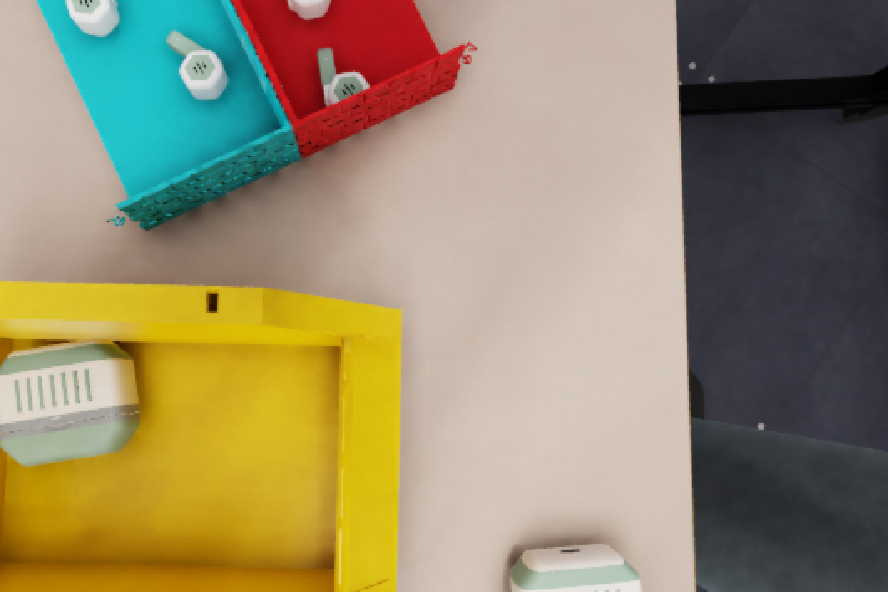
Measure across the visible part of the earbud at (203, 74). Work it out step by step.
Physical size ≈ 2.9 cm
Edges: (185, 36), (215, 98)
Apparent size = √((215 − 185)² + (98 − 36)²) = 69 px
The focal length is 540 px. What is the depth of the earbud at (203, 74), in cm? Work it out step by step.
Distance = focal length × physical size ÷ apparent size = 540 × 2.9 ÷ 69 = 22.7 cm
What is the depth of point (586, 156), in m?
0.231
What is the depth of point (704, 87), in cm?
92.3
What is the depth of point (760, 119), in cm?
105.5
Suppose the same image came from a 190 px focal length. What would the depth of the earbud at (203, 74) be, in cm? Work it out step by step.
Distance = focal length × physical size ÷ apparent size = 190 × 2.9 ÷ 69 = 8.0 cm
